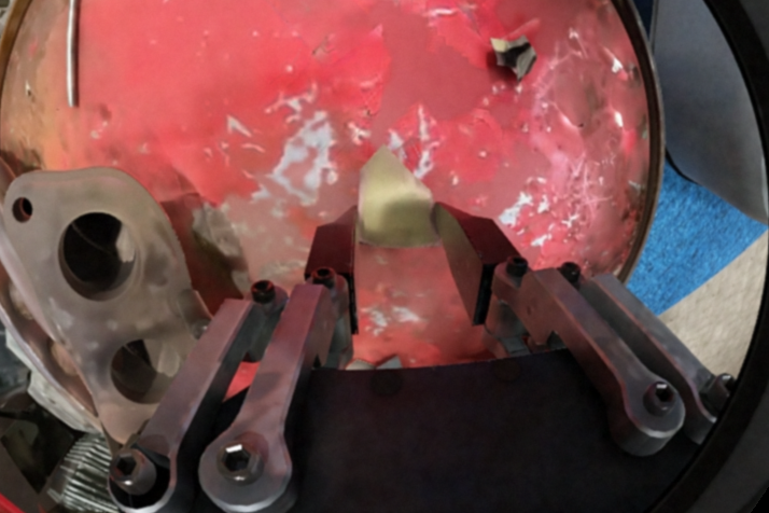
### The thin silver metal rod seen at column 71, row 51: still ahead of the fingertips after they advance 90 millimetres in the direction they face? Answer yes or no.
no

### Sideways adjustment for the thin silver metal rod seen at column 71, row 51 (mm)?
left: 198

